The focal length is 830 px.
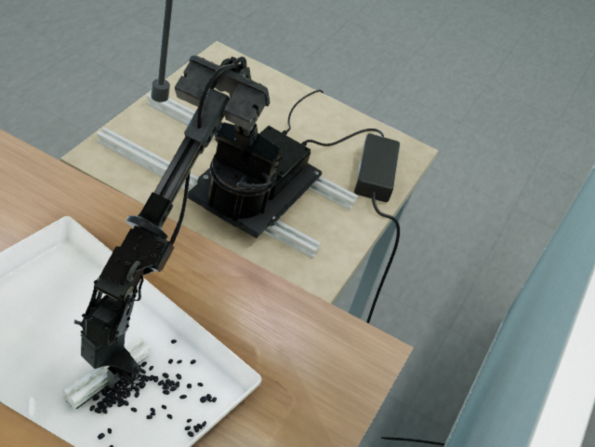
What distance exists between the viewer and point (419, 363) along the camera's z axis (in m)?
2.129

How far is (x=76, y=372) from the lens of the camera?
105.4 centimetres

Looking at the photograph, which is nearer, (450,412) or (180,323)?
(180,323)

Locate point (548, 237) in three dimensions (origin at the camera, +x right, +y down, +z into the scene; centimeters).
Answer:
(79.1, 4.2, 257.9)

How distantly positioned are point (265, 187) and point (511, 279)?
4.446 feet

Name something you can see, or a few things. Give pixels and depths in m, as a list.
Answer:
- silver aluminium profile bar (78, 391): 1.008 m

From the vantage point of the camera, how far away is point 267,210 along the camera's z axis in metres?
1.312

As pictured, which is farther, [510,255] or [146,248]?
[510,255]

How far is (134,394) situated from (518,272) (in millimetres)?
1638

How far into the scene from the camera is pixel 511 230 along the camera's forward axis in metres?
2.566

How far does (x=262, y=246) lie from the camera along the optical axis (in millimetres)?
1306

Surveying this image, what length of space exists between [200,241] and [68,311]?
231 mm

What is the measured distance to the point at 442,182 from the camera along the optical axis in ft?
8.747

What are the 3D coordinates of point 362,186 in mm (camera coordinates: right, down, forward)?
(111, -63, 1416)

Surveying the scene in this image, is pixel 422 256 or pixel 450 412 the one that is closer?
pixel 450 412

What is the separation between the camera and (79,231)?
1.187m

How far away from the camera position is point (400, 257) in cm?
238.6

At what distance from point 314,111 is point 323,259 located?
1.251ft
